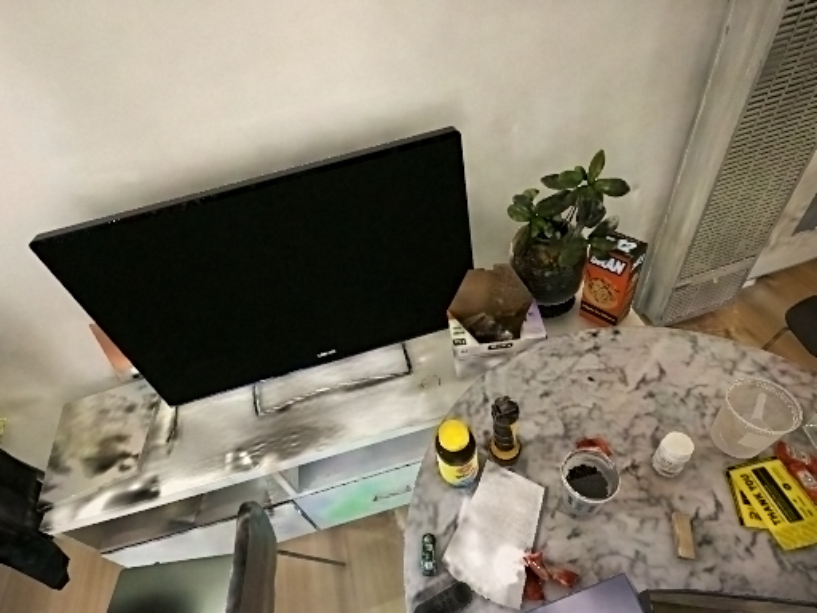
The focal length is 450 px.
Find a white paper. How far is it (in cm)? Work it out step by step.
Position in the image: (474, 549)
Edge pixels: (476, 591), (531, 482)
Apparent size = √((531 - 476)² + (591 - 482)²) = 122 px
True size ≈ 22.6 cm
Distance = focal length × true size / apparent size = 450 × 22.6 / 122 = 83.4 cm
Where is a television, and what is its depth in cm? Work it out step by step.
Position in the image: (158, 299)
Edge pixels: (106, 336), (470, 241)
Apparent size = √((470 - 106)² + (336 - 241)²) = 376 px
True size ≈ 94.3 cm
Distance = focal length × true size / apparent size = 450 × 94.3 / 376 = 112.9 cm
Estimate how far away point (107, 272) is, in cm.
100.5
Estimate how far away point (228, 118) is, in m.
1.052
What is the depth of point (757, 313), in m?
1.994
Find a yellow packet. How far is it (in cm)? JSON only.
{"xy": [773, 482], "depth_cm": 84.7}
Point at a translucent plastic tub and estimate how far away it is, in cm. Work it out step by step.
Position in the image: (744, 396)
Edge pixels: (742, 458), (773, 381)
Apparent size = √((773 - 742)² + (458 - 381)²) = 83 px
True size ≈ 16.1 cm
Distance = focal length × true size / apparent size = 450 × 16.1 / 83 = 87.3 cm
